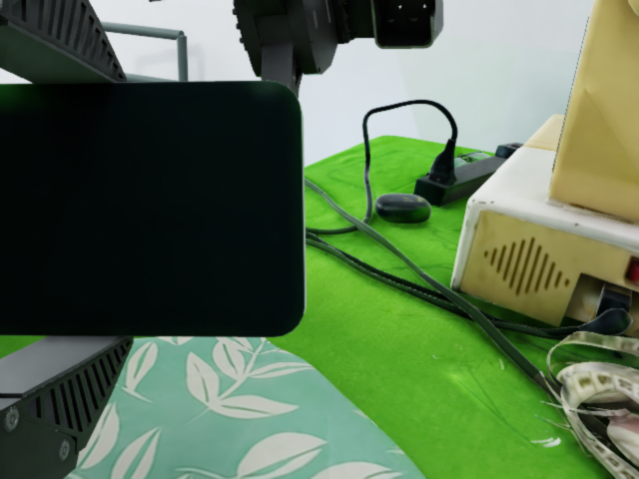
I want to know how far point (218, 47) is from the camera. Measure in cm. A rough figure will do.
128 cm
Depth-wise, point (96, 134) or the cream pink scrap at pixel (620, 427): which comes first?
point (96, 134)
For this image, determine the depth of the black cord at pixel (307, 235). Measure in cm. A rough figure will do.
49 cm
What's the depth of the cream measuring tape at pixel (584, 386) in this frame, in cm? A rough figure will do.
30 cm
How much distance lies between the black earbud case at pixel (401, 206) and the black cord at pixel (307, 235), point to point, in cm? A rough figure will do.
10 cm
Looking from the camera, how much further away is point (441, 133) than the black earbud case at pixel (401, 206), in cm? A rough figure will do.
45 cm
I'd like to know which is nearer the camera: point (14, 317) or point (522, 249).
point (14, 317)
